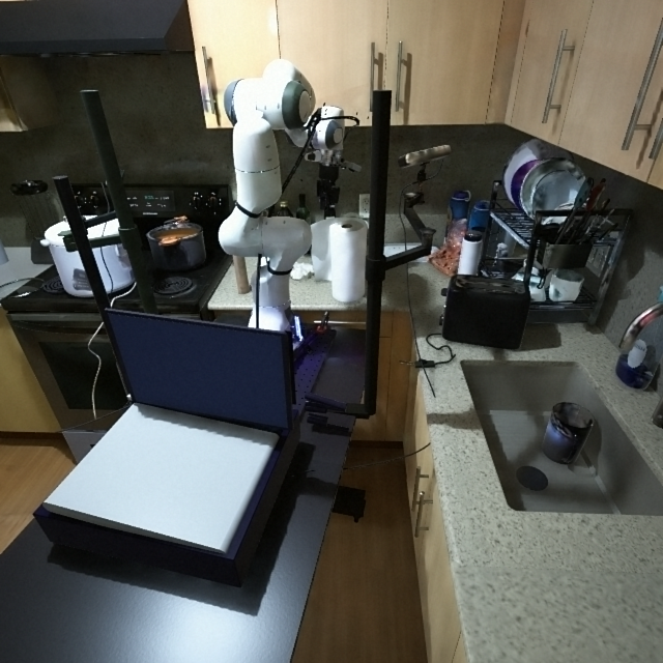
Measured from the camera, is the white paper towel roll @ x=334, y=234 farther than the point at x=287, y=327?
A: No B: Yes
B
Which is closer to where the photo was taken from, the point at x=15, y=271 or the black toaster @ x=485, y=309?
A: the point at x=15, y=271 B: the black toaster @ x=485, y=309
B
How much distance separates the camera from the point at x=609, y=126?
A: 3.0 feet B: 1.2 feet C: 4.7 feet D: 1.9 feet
A
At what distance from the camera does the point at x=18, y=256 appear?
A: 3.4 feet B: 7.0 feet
B
